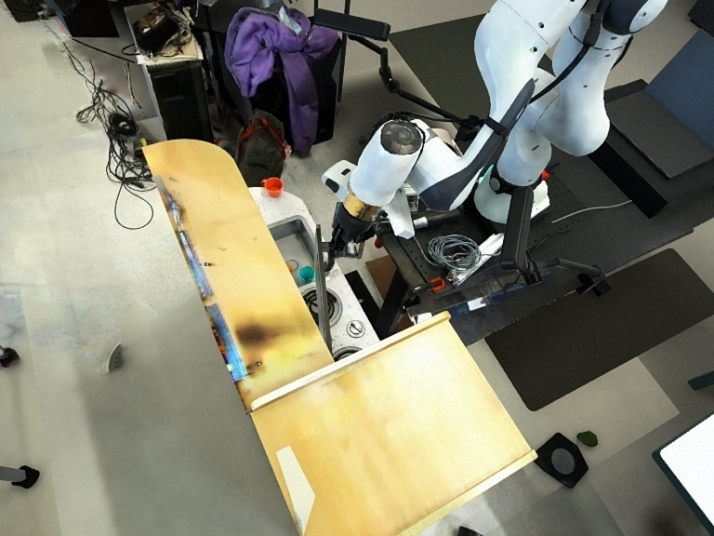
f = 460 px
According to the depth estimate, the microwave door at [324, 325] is 2.8ft from the camera.
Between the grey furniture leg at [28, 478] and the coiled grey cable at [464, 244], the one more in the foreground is the coiled grey cable.
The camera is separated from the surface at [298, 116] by 6.9ft.
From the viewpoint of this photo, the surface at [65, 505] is 4.9ft away.
